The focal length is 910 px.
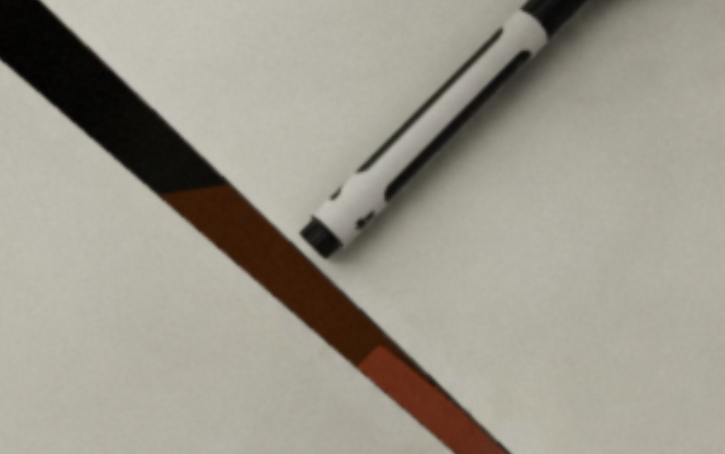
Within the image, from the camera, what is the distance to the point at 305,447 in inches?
7.74

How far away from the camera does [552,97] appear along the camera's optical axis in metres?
0.215

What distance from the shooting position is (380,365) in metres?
0.870

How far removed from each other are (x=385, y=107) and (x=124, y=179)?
0.072m

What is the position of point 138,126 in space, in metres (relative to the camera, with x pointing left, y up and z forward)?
(0.268, 0.122, 1.108)

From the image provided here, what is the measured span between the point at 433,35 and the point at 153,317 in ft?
0.325

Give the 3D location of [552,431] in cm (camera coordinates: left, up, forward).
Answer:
(-3.8, -4.0, 18.2)

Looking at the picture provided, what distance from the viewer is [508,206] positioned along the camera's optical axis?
0.206 m

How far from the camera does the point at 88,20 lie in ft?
0.901

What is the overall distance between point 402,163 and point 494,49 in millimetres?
35

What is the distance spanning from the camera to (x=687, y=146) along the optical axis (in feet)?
0.653

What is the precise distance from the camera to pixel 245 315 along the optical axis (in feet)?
0.705

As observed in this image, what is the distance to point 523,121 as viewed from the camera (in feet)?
0.704

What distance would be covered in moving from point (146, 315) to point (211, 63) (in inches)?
2.86

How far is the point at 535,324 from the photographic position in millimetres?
192

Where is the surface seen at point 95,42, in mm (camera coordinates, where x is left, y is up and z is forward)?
(78, 55, 270)

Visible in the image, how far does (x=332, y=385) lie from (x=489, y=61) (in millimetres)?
82
